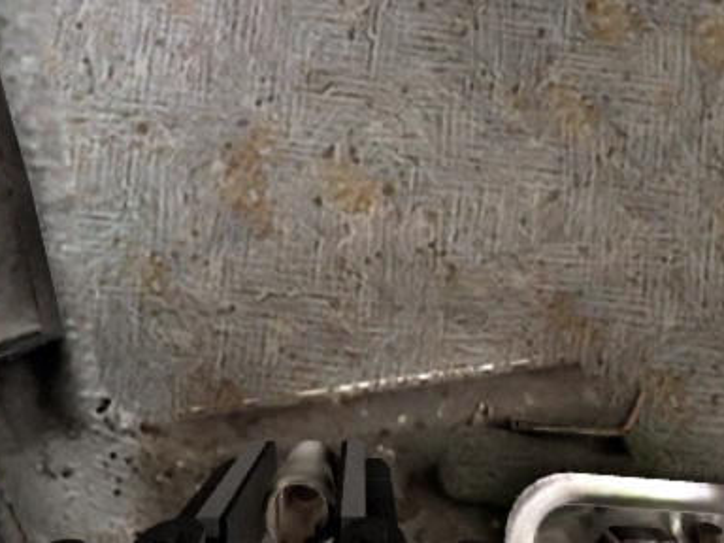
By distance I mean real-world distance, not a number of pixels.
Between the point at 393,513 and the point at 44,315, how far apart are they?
8.37 inches

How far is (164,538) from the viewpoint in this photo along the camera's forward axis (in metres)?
0.065

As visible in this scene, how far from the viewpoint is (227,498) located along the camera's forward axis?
8.0 cm

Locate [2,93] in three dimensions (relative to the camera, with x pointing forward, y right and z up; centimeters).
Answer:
(20.7, -20.2, 10.0)

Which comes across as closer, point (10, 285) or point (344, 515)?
point (344, 515)

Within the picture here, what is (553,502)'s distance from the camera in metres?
0.173

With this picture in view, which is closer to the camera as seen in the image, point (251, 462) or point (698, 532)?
point (251, 462)

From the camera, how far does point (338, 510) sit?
0.250 ft

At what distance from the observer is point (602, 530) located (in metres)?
0.201

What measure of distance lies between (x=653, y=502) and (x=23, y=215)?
0.353 meters

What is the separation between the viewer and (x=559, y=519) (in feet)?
0.660

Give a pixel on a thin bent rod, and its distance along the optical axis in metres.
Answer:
(640,400), 0.200 metres

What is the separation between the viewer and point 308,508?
10.6 centimetres

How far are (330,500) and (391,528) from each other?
0.029 metres

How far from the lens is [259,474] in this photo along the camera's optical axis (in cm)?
9.5

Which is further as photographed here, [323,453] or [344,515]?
[323,453]

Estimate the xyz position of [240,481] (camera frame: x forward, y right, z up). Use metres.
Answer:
(0.087, -0.029, -0.050)
